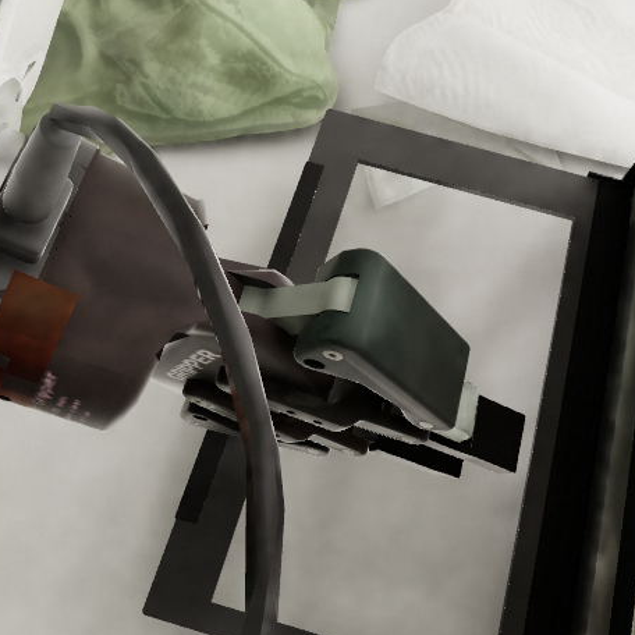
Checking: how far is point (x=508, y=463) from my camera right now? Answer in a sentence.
The scene depth at point (x=508, y=463) is 23.5 centimeters.
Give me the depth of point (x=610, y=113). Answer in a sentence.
Measured from the camera, point (x=610, y=113) is 43.5 centimeters away.
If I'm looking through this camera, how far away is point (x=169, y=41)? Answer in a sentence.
Seen from the camera, point (x=169, y=41) lies at a depth of 44.5 centimeters.
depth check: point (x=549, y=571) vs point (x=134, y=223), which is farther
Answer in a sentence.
Of point (x=549, y=571) and point (x=134, y=223), the camera is farther from point (x=549, y=571).
